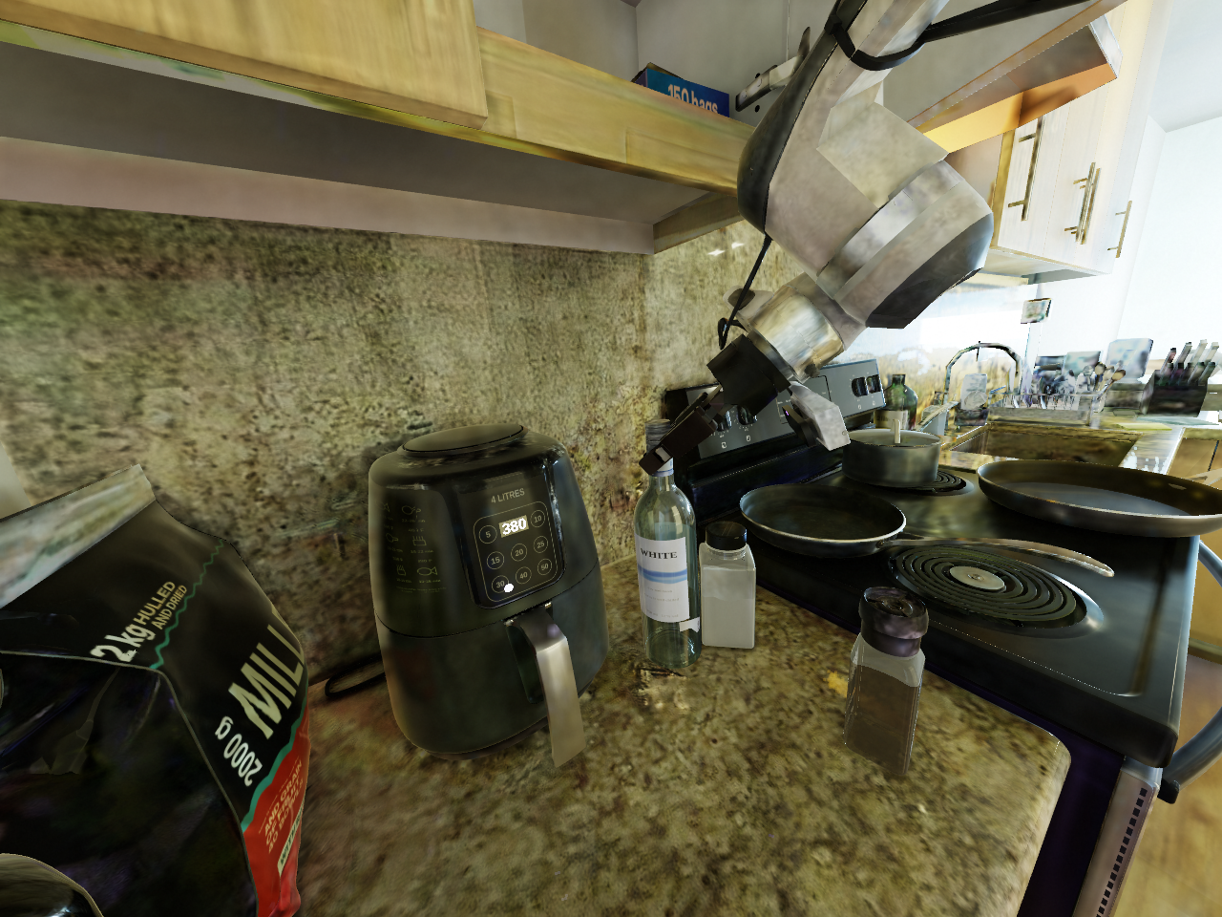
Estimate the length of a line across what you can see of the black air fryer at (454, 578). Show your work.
Real span ≈ 23.3 cm
Opposite edges: (372, 595), (596, 550)
Span in the image = √((596 - 372)² + (595 - 550)²) = 228 px
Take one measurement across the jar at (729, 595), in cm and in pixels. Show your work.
Real span ≈ 7.3 cm
Opposite edges: (700, 595), (755, 595)
Span in the image = 755 - 700 = 55 px
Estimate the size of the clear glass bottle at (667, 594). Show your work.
Real span ≈ 25.4 cm
Opposite edges: (661, 466), (671, 668)
Span in the image = √((671 - 661)² + (668 - 466)²) = 202 px
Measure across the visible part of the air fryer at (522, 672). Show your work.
Real span ≈ 22.5 cm
Opposite edges: (400, 697), (606, 656)
Span in the image = √((606 - 400)² + (697 - 656)²) = 210 px
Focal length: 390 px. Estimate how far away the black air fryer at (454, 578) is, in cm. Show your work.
Depth = focal length · real span / span in the image = 390 · 23.3 / 228 = 39.9 cm
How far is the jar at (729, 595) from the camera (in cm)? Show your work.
Depth = focal length · real span / span in the image = 390 · 7.3 / 55 = 51.8 cm
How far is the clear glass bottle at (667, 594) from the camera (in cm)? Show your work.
Depth = focal length · real span / span in the image = 390 · 25.4 / 202 = 49.0 cm
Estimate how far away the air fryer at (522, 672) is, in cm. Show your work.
Depth = focal length · real span / span in the image = 390 · 22.5 / 210 = 41.8 cm
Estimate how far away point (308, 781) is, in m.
0.418
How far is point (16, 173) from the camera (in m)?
0.349
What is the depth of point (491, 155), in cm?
43.7
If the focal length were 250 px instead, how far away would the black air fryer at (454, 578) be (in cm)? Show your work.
Depth = focal length · real span / span in the image = 250 · 23.3 / 228 = 25.5 cm
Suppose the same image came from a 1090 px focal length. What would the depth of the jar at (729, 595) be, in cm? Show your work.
Depth = focal length · real span / span in the image = 1090 · 7.3 / 55 = 144.7 cm
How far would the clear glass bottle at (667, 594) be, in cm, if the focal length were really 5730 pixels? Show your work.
Depth = focal length · real span / span in the image = 5730 · 25.4 / 202 = 720.5 cm
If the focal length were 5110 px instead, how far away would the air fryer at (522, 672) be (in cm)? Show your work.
Depth = focal length · real span / span in the image = 5110 · 22.5 / 210 = 547.5 cm
